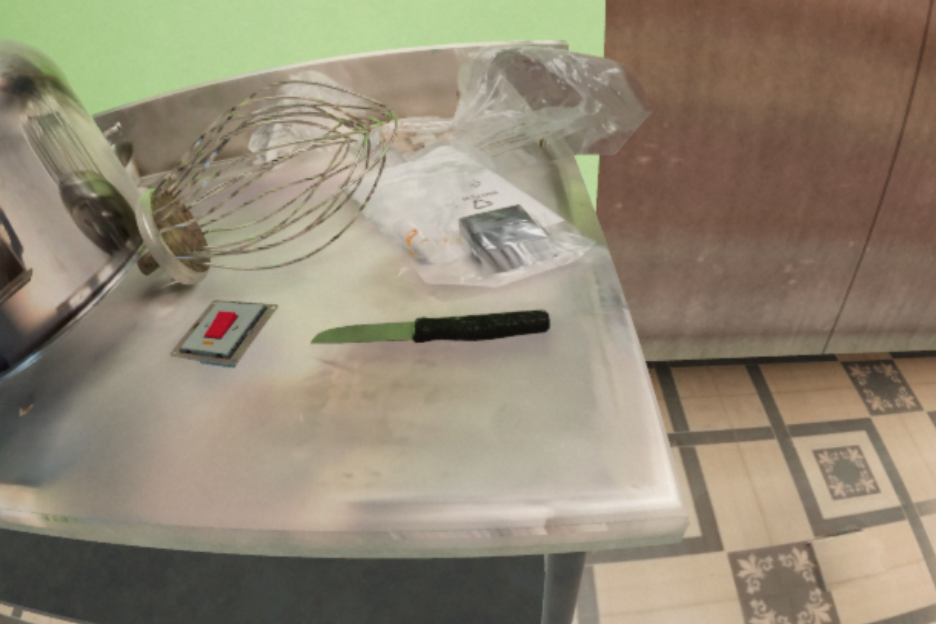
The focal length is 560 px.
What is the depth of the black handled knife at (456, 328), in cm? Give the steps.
True span ≈ 21.0 cm
Opposite edges: (313, 338), (550, 322)
Span in the image = √((550 - 313)² + (338 - 322)²) = 238 px
Depth = focal length × true span / span in the image = 560 × 21.0 / 238 = 49.4 cm
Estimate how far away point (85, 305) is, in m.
0.486
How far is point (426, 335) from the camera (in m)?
0.476
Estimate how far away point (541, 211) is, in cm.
63.2
